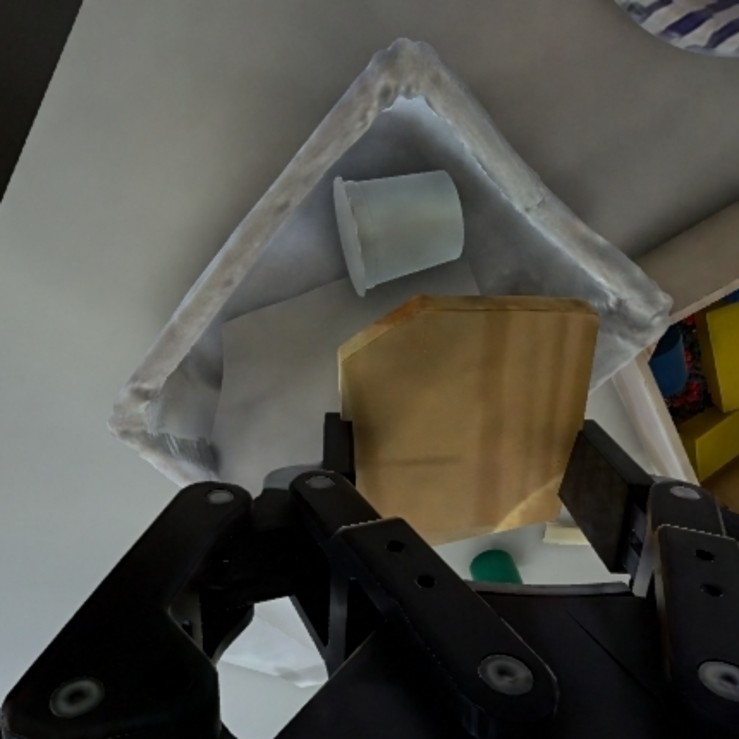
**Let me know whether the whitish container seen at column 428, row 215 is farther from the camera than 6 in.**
yes

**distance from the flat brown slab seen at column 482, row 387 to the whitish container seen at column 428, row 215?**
12.8 cm

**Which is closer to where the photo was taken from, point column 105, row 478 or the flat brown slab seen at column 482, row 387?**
the flat brown slab seen at column 482, row 387

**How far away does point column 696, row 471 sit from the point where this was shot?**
34.1 cm

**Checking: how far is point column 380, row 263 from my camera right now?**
26.5 cm

